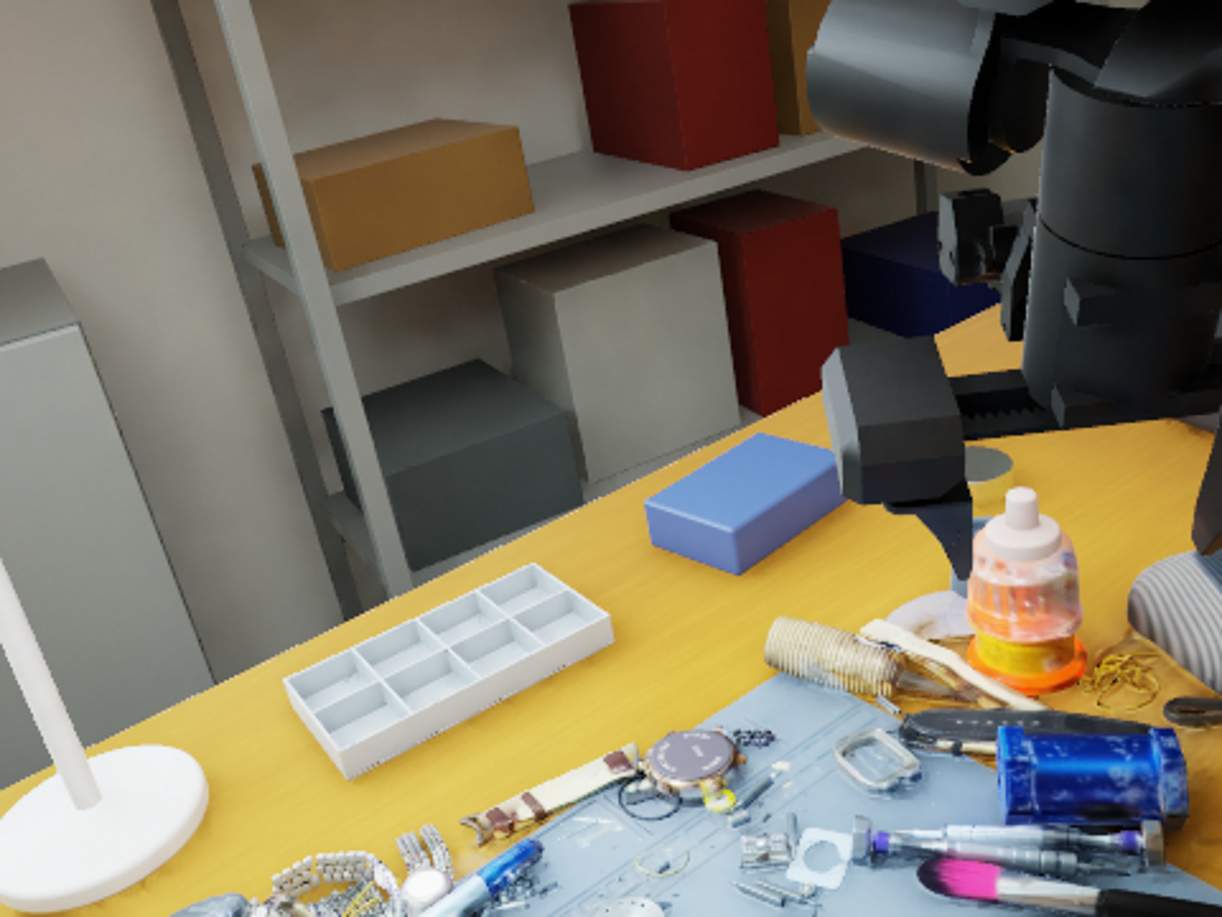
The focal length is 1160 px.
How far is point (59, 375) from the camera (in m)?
1.19
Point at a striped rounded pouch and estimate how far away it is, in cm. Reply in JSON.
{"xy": [1179, 602], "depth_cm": 57.5}
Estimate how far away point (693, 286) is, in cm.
171.9
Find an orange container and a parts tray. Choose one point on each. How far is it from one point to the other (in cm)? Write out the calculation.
Orange container: pixel (1009, 556), depth ≈ 56.0 cm
Parts tray: pixel (490, 655), depth ≈ 69.0 cm
Gap in the image plane ≈ 27.3 cm
Depth gap = 69.0 − 56.0 = 13.0 cm
Distance = √(gap in the image plane² + depth gap²) = √(27.3² + 13.0²) = 30.2 cm
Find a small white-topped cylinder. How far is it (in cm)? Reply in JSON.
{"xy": [436, 885], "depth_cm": 50.8}
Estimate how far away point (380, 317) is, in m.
1.84
